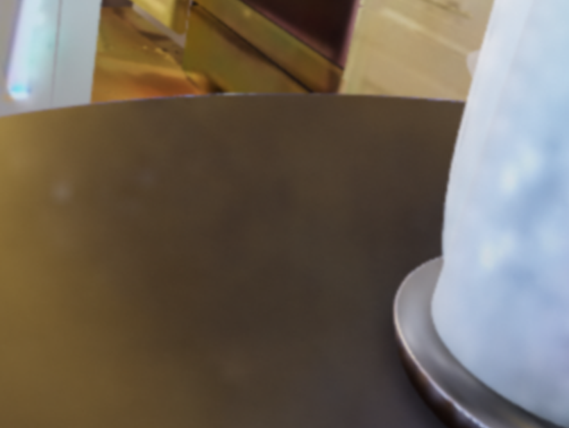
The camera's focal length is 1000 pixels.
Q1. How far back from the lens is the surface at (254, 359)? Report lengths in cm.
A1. 38.3

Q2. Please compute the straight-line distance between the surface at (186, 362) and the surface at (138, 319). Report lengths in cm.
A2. 3.1

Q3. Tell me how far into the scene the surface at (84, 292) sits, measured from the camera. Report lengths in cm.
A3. 40.0

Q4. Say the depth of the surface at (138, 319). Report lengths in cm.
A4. 39.1

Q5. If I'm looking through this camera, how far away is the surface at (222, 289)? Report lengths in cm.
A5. 42.3

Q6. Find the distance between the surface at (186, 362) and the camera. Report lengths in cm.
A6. 37.2

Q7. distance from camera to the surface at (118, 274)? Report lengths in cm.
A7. 41.8

